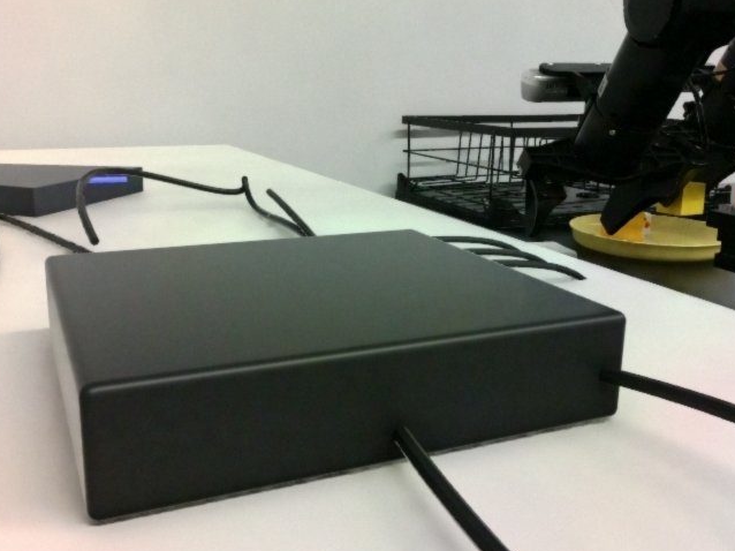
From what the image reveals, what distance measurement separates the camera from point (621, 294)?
0.391 meters

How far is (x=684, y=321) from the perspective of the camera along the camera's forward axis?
35.1 centimetres

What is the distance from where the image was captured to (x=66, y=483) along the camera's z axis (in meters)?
0.205

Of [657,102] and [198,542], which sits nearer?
[198,542]

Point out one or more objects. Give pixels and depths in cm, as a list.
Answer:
- black box (204,379): 18.8 cm
- black dish rack (509,205): 98.0 cm
- yellow cube (683,205): 84.1 cm

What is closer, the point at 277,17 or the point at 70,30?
the point at 70,30

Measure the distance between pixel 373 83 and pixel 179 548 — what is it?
1.070m

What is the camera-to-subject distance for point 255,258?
0.978ft

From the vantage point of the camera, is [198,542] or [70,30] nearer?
[198,542]

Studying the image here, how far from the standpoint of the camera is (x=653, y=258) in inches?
33.07

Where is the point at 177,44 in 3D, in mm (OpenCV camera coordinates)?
(-257, -313, 1052)

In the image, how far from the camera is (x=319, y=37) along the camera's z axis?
44.62 inches

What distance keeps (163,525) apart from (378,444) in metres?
0.059

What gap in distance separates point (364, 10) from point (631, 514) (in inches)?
41.71

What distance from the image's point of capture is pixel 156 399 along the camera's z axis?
0.183 metres

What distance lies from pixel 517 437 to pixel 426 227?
0.319m

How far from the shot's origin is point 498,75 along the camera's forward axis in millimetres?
1281

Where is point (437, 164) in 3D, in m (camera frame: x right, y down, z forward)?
(0.113, -0.180, 1.270)
